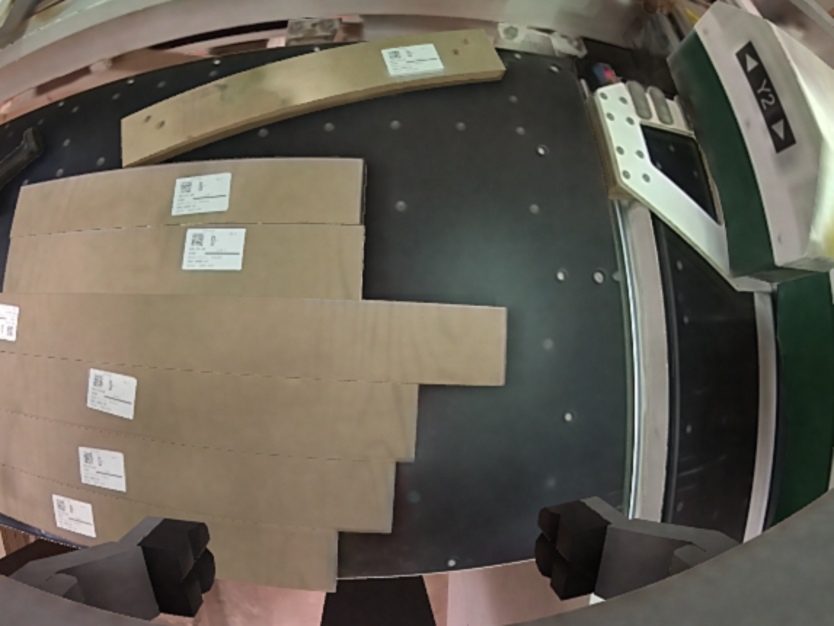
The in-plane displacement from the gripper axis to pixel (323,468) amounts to 3.7 centimeters to the left and 7.4 centimeters down.
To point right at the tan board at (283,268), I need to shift 7.4 centimeters to the left and 10.5 centimeters up.
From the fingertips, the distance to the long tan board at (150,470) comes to 35.0 centimeters.
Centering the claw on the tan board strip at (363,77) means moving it 0.2 centimeters to the left and 31.8 centimeters up.
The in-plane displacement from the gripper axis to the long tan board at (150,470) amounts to 21.1 centimeters to the left and 8.9 centimeters down.
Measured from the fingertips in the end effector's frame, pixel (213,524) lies 14.7 centimeters to the left, 13.8 centimeters down and 26.0 centimeters forward.
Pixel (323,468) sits 27.7 centimeters from the gripper's fingertips.
